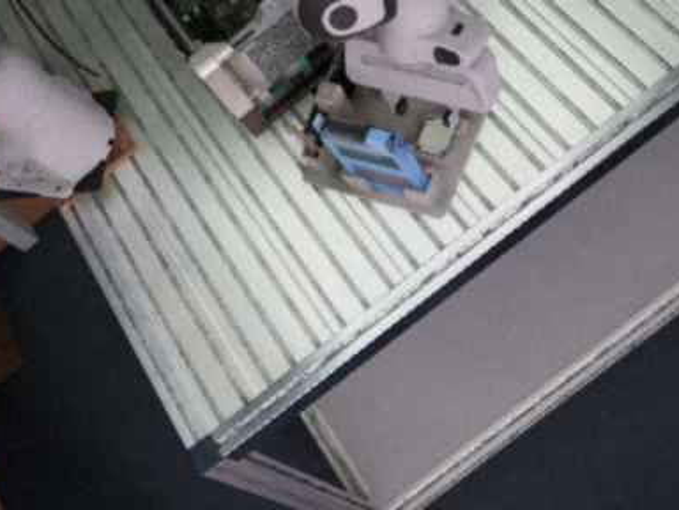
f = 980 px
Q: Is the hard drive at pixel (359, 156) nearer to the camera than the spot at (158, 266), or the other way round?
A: the hard drive at pixel (359, 156)
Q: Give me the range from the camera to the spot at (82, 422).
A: approx. 2.35 meters
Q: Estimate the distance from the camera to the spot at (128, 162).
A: approx. 1.50 meters
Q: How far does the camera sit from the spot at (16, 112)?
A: approx. 1.35 meters
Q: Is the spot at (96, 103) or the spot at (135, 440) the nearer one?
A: the spot at (96, 103)
